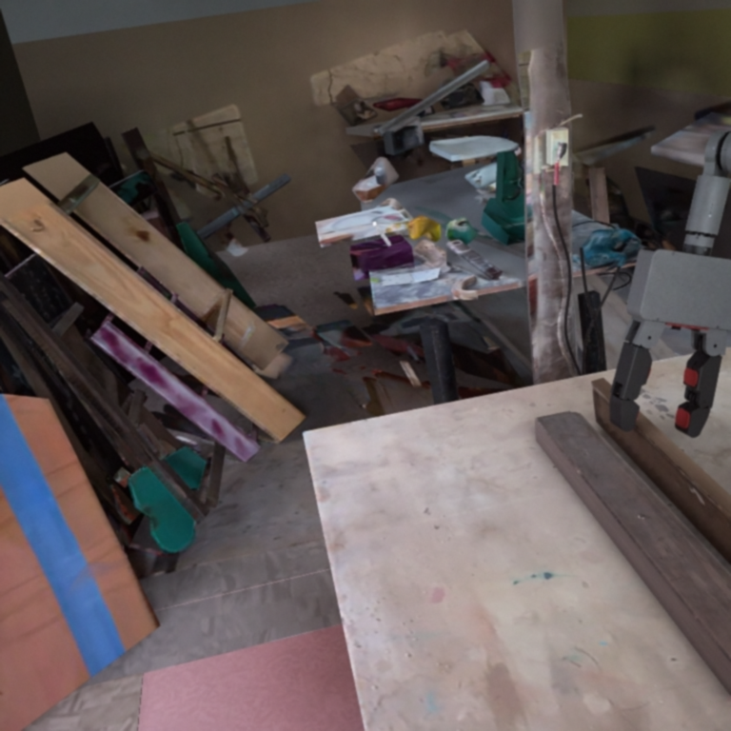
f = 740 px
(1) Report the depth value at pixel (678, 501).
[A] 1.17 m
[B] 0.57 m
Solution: [A]
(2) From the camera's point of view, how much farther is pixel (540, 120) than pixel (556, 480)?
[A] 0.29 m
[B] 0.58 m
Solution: [B]
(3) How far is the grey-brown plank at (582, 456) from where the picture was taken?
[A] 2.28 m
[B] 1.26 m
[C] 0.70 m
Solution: [B]
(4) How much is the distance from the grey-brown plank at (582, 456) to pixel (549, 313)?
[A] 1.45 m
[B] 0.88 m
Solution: [B]
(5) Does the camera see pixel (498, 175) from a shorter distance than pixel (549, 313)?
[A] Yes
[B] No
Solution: [B]
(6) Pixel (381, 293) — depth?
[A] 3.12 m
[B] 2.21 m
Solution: [B]
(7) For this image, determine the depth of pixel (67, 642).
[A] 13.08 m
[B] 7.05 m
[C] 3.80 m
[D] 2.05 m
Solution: [D]
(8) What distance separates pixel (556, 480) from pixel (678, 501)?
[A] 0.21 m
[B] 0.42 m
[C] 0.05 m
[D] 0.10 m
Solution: [A]
